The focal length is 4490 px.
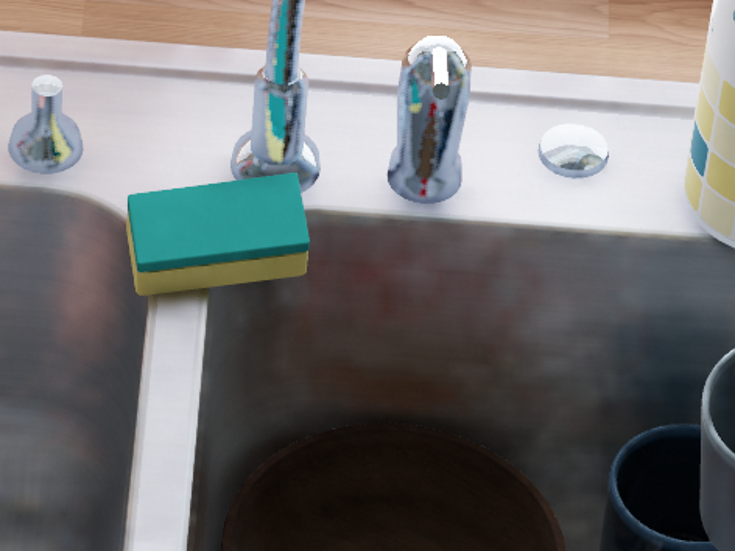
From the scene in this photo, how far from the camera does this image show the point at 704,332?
2.401 meters

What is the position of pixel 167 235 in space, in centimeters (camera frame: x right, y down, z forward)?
(-10.2, -2.0, 229.7)

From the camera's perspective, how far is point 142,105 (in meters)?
2.398

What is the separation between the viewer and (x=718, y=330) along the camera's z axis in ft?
7.873

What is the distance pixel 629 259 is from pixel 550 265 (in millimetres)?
42

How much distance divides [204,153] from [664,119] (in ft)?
0.821

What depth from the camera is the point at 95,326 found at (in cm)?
240.0

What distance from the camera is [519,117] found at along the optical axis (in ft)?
7.911

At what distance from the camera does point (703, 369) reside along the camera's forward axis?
2.420 meters

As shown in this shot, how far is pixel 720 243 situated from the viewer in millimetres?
2357

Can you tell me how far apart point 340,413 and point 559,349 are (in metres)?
0.129

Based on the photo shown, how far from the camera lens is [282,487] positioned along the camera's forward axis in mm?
2428

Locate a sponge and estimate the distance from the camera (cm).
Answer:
(223, 228), 230.3 cm

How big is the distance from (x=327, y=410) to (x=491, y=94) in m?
0.195

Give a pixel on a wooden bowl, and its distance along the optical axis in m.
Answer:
[421, 509], 2.454 m

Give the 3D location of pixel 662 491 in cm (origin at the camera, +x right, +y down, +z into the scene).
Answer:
(16.0, 11.7, 242.9)
